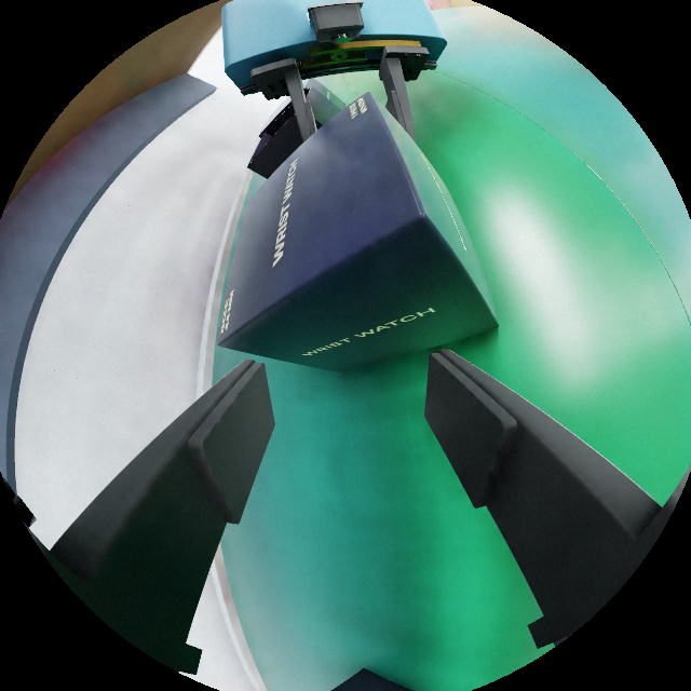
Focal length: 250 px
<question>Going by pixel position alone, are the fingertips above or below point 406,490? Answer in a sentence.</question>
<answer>In the image, the fingertips are above point 406,490.</answer>
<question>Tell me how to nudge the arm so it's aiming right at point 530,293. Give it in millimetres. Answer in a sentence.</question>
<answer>To aim the arm at point 530,293, jog it 75 mm to the right and 33 mm up.</answer>
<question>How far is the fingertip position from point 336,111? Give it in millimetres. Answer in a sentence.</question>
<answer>The Euclidean distance from the gripper fingertips to point 336,111 is 292 mm.</answer>
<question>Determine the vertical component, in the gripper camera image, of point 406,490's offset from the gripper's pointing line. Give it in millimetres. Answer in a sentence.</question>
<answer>To line the gripper up with point 406,490 in its own frame, it must move 58 mm down.</answer>
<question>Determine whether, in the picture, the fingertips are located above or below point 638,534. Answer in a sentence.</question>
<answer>The fingertips appear above point 638,534 in the picture.</answer>
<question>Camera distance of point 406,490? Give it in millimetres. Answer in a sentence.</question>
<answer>Measured from the camera, point 406,490 is 101 mm away.</answer>
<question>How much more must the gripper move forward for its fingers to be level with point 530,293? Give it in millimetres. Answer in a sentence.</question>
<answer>Along the gripper's pointing direction, point 530,293 lies ahead of the fingertips by 14 mm.</answer>
